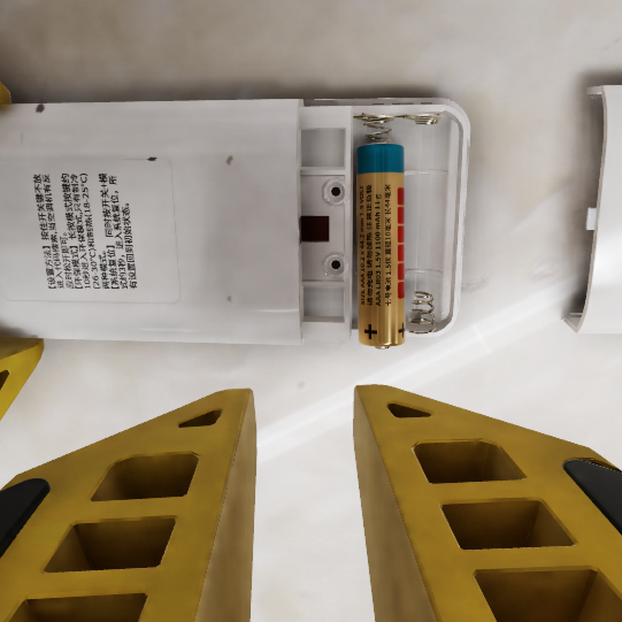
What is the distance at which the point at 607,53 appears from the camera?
12.4 centimetres

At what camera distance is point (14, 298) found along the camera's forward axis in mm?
131

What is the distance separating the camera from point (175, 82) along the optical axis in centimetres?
13.2

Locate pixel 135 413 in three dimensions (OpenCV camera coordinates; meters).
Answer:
(-0.048, 0.027, 0.160)

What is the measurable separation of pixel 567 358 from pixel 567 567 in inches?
4.11

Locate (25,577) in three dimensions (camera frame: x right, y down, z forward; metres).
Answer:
(-0.025, 0.023, 0.052)

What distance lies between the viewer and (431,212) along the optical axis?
0.129 metres

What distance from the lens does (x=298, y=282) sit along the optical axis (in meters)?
0.124

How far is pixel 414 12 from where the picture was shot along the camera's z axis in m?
0.124

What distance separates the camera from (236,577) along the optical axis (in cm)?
7.2

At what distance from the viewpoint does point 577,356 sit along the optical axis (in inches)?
5.75

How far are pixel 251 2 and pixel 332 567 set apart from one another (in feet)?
0.488

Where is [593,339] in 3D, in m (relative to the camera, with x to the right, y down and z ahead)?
(0.069, 0.007, 0.144)

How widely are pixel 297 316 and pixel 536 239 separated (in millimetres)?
60

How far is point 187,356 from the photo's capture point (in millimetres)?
154

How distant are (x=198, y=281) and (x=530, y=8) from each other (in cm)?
9.2
